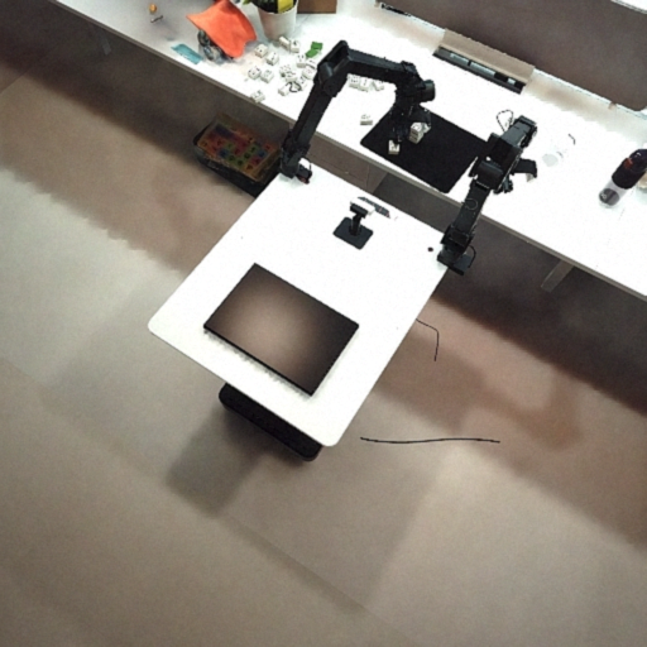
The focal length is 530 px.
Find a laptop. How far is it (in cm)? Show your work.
Position in the image: (295, 330)
Endpoints: (228, 293), (336, 361)
Size in the image = sqrt((336 - 228)^2 + (361 - 293)^2) = 128 px
Physical size: about 38.1 cm
Depth = focal length * physical size / size in the image = 530 * 38.1 / 128 = 157.8 cm
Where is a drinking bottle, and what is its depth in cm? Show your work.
Position in the image: (638, 158)
Endpoints: (616, 169), (634, 185)
Size in the image = sqrt((634 - 616)^2 + (185 - 169)^2) = 24 px
Physical size: about 7.7 cm
Depth = focal length * physical size / size in the image = 530 * 7.7 / 24 = 170.0 cm
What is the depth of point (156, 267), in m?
2.517
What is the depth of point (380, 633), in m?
1.933
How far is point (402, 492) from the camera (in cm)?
213.4
